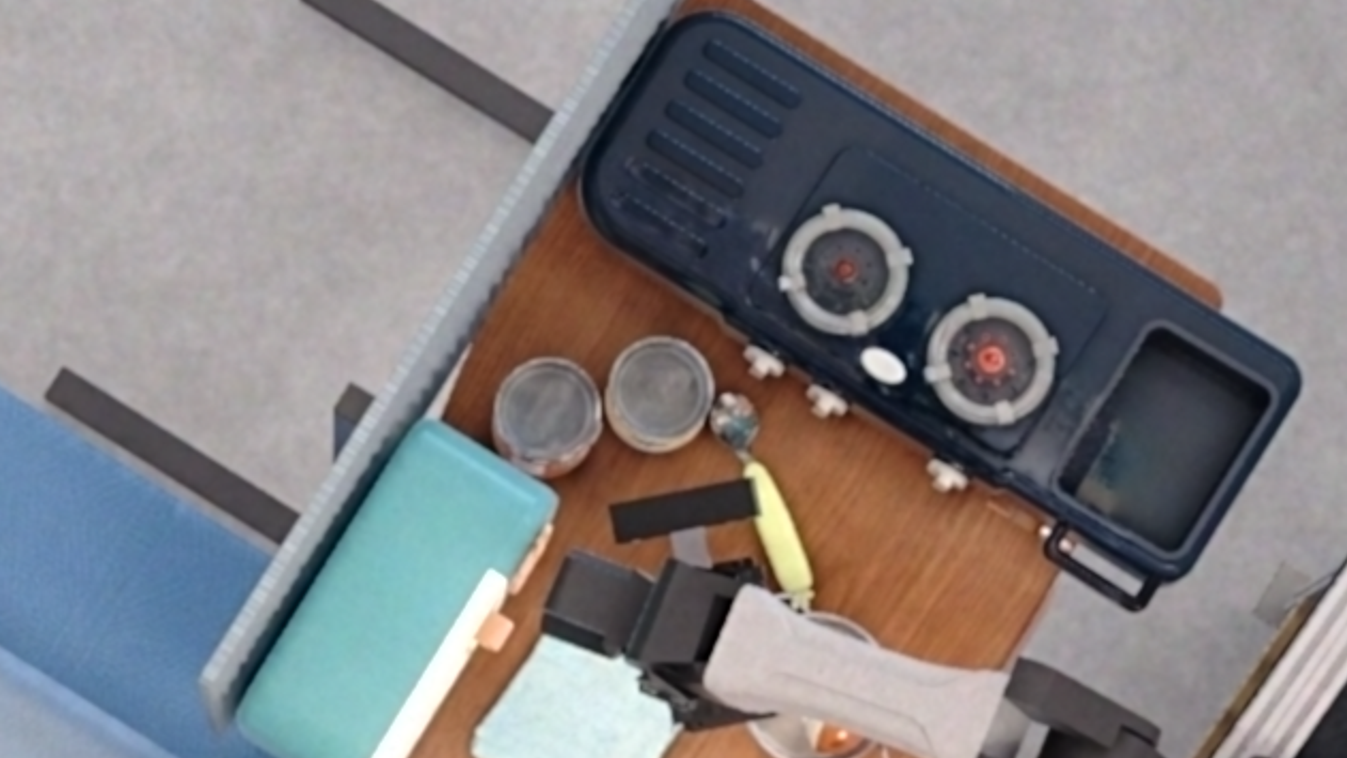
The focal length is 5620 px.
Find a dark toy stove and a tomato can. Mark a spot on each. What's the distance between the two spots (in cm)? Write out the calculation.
Dark toy stove: at (872, 282), depth ≈ 361.1 cm
Tomato can: at (553, 411), depth ≈ 357.7 cm
Difference in the image plane ≈ 22.2 cm
Depth difference = 361.1 - 357.7 = 3.4 cm
Distance = √(difference in the image plane² + depth difference²) = √(22.2² + 3.4²) = 22.5 cm
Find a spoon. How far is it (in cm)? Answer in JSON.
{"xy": [739, 419], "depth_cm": 364.9}
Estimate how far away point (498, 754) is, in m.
3.625
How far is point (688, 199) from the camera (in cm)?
361.8
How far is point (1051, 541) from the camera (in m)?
3.607
